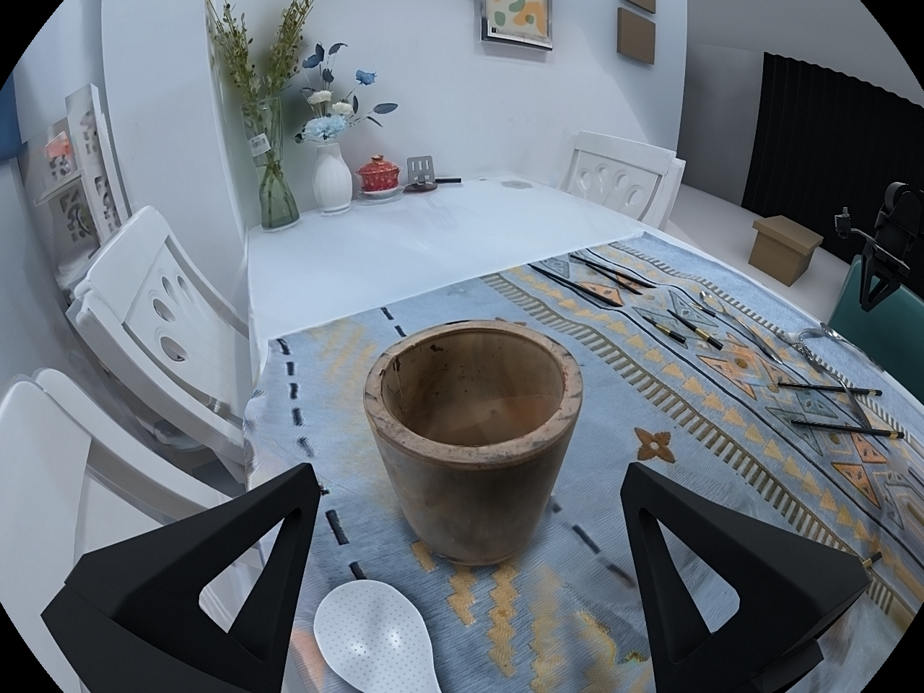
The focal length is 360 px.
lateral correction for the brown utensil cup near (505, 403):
Right
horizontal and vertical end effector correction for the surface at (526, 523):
Right: 29mm, down: 69mm
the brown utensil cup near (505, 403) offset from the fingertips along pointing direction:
104mm
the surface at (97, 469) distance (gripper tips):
249mm
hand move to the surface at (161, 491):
Left: 216mm, down: 86mm, forward: 41mm
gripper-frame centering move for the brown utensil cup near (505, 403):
Right: 21mm, down: 36mm
